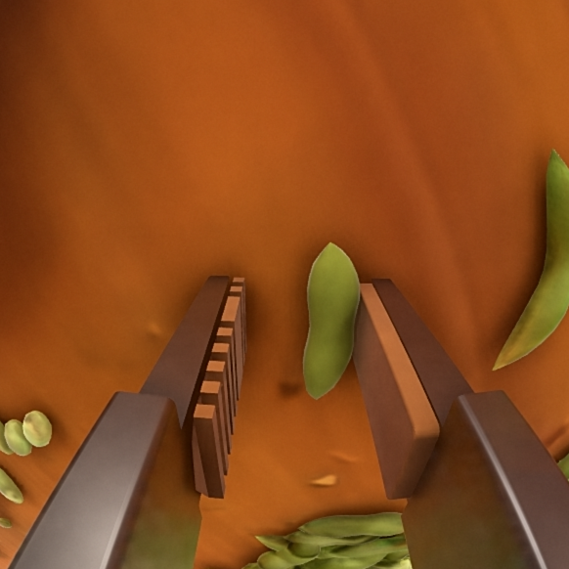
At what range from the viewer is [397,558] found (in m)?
0.107

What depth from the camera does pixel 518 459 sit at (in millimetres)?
24

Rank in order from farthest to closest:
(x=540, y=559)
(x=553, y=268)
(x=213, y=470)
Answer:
(x=553, y=268)
(x=213, y=470)
(x=540, y=559)

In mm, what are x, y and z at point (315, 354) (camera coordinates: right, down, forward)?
(6, 13, 65)

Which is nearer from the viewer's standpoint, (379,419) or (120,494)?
(120,494)

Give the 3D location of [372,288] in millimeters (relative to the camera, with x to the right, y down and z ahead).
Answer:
(16, 1, 67)

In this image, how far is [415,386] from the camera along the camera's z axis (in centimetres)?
4.2

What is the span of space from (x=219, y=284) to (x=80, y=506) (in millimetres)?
49

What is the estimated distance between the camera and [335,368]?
66 mm

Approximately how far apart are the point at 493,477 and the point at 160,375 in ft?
0.122

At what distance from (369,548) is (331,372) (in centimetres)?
8.5

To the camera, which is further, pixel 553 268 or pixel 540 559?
pixel 553 268

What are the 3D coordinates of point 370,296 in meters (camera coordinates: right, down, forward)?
(0.015, 0.002, 0.064)

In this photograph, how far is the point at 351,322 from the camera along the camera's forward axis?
0.065 m

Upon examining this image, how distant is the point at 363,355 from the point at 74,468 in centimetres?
4.9

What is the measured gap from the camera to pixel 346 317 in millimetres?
63

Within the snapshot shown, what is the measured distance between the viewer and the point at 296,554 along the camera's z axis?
103mm

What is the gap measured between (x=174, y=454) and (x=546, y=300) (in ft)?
0.247

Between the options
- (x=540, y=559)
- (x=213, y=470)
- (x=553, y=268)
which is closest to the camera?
(x=540, y=559)

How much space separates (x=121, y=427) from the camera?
0.028m

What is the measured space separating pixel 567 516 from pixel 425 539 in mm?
20

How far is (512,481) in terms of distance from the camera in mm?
22
